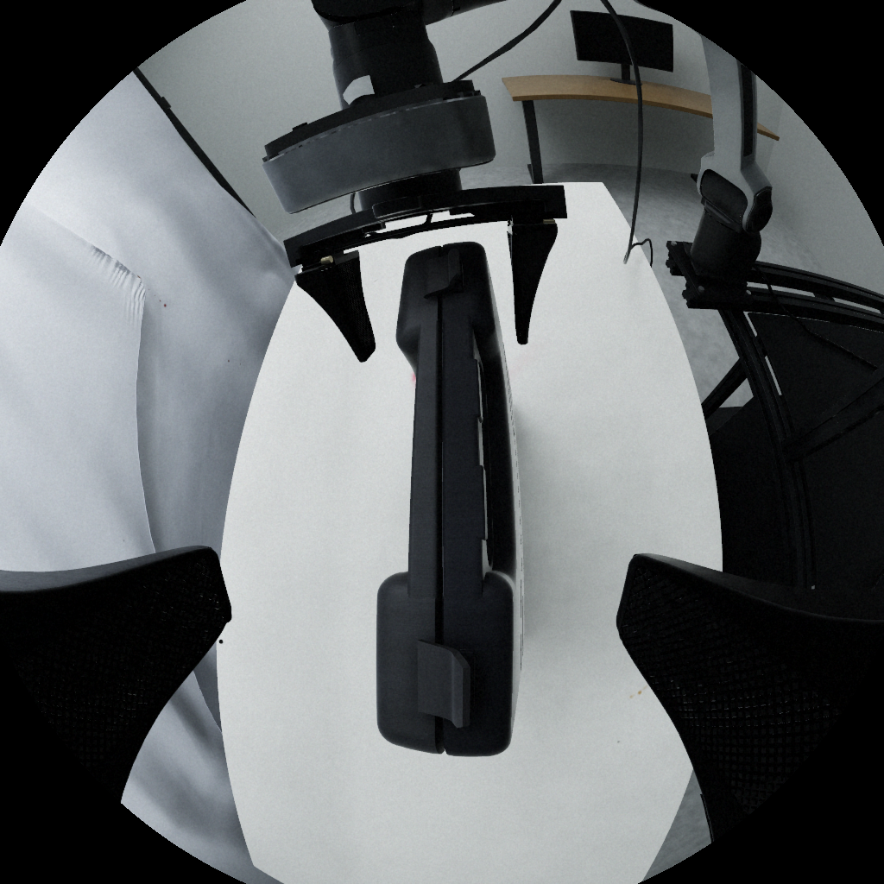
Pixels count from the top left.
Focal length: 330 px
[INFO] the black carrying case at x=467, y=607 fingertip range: 5cm
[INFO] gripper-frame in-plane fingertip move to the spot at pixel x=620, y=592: right 18cm and down 13cm
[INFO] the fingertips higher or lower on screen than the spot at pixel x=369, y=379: lower
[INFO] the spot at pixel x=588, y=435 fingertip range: 32cm
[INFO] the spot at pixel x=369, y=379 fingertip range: 40cm
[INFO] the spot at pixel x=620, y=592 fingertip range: 30cm
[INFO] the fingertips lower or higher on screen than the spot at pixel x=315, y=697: higher
